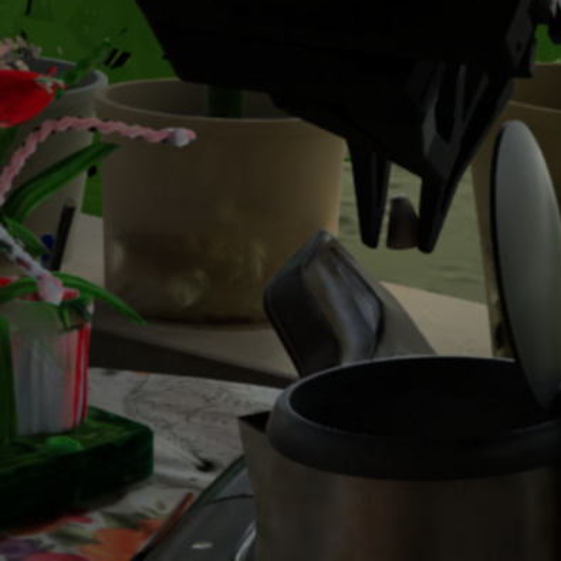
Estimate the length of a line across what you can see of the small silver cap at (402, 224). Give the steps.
Physical size ≈ 2.1 cm
Endpoints: (401, 249), (405, 194)
Size in pixels = √((405 - 401)² + (249 - 194)²) = 55 px
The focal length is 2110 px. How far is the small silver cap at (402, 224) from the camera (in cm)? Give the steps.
Distance from the camera = focal length · physical size / size in pixels = 2110 · 2.1 / 55 = 80.6 cm
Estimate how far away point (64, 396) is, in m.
1.308
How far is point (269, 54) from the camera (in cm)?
53.7
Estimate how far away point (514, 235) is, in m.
0.716
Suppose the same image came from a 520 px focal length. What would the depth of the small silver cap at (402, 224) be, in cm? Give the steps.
Distance from the camera = focal length · physical size / size in pixels = 520 · 2.1 / 55 = 19.9 cm
